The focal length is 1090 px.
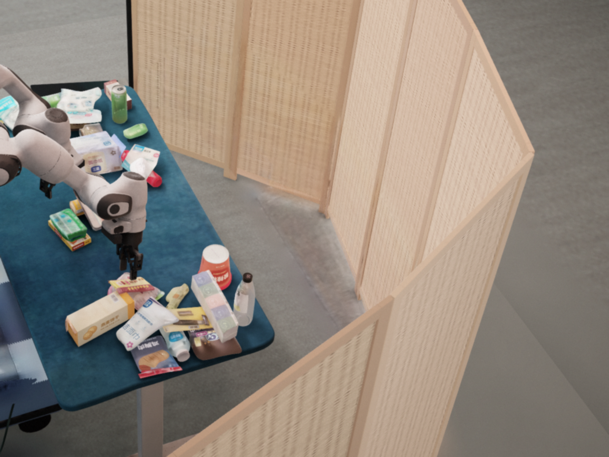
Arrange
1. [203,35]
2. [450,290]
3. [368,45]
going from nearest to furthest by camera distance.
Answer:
1. [450,290]
2. [368,45]
3. [203,35]

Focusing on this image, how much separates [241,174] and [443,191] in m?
1.733

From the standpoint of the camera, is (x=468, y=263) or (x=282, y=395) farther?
(x=468, y=263)

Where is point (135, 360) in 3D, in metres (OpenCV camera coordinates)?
(-0.516, 0.402, 3.347)

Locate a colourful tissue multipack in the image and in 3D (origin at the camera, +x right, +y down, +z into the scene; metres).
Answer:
[200, 283], at (-0.330, 0.174, 3.463)

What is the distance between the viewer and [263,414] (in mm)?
2253

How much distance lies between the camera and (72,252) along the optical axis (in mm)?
3659

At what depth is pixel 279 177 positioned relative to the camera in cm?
498.4

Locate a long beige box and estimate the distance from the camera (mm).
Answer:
(88, 318), 3374 mm

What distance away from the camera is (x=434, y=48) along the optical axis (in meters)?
3.488

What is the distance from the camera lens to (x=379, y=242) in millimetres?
4276

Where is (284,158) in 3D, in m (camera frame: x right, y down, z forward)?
(-0.088, -0.314, 4.892)

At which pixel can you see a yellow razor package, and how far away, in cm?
[190, 322], 340.1 cm

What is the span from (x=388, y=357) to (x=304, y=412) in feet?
1.024

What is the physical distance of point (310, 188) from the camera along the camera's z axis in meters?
4.945

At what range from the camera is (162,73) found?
4859 mm

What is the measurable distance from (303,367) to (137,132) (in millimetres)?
2027

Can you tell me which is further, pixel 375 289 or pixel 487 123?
pixel 375 289

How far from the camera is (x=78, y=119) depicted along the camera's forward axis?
157.55 inches

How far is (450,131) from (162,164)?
114.4 centimetres
